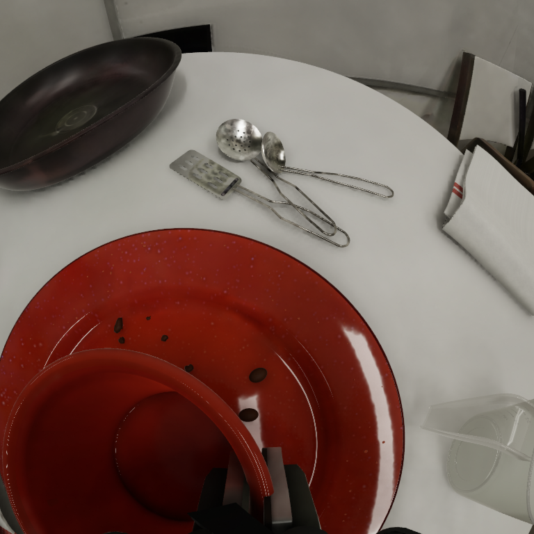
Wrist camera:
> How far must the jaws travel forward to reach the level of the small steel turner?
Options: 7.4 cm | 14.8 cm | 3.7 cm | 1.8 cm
14.8 cm
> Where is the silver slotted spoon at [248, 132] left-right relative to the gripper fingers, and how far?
left: 0.4 cm
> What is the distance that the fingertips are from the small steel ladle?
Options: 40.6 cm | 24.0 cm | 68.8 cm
24.0 cm
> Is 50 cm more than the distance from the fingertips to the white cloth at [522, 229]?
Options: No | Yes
Yes
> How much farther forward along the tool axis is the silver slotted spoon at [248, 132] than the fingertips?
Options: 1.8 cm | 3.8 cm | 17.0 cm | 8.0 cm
17.0 cm
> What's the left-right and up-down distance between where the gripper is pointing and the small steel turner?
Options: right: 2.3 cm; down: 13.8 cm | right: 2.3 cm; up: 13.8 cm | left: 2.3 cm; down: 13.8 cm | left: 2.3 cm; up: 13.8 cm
left: 2.3 cm; up: 13.8 cm
